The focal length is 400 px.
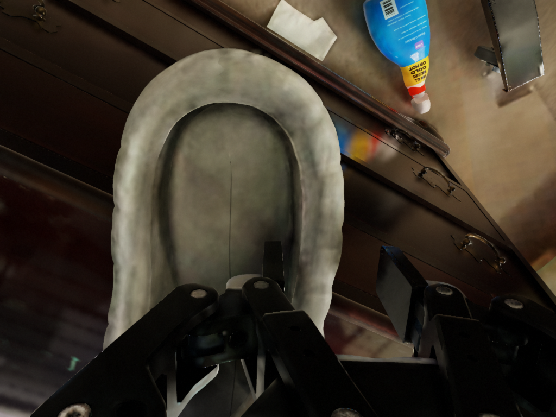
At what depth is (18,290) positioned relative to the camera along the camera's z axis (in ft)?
0.717

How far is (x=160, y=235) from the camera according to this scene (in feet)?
0.545

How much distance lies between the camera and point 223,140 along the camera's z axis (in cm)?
15.5

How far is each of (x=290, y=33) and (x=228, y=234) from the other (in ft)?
2.668

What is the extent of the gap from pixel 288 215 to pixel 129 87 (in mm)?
249

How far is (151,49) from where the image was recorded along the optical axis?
43.5 centimetres

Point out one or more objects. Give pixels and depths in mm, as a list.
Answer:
- tissue (305, 38): 887 mm

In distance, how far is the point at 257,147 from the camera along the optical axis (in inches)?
6.14

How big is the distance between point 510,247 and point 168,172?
0.589 m

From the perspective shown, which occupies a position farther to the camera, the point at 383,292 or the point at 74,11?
the point at 74,11

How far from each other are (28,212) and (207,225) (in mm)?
91

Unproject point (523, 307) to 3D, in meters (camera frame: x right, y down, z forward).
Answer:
(0.072, 0.029, 0.117)

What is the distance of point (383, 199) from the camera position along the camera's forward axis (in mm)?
478

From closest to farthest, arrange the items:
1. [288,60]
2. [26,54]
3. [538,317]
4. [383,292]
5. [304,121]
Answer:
[538,317] < [304,121] < [383,292] < [26,54] < [288,60]

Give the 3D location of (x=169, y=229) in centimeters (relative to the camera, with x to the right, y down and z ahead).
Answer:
(-4.6, 0.9, 17.2)

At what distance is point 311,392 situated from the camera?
0.074 m

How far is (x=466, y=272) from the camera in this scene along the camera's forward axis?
17.39 inches

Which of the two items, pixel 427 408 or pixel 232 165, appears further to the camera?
pixel 232 165
